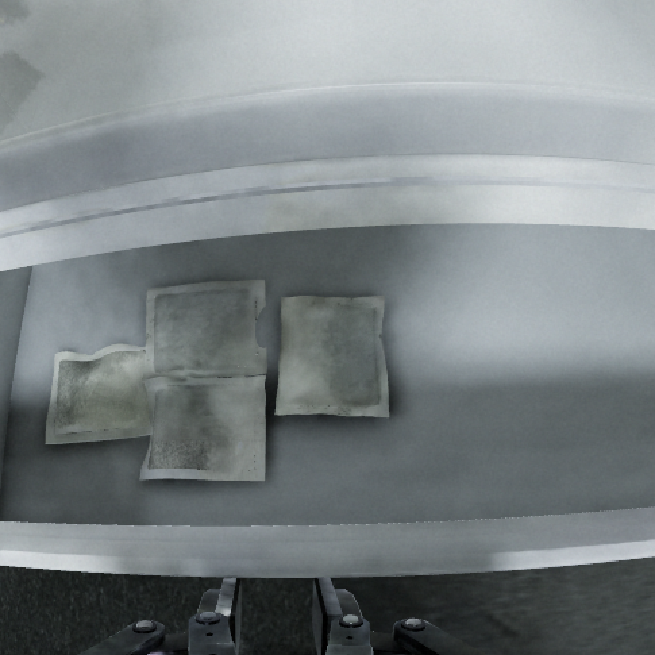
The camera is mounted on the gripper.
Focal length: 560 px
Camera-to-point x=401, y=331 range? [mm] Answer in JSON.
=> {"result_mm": 338}
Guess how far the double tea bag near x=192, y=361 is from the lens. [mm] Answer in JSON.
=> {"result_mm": 332}
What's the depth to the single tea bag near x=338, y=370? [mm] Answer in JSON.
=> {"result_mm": 319}
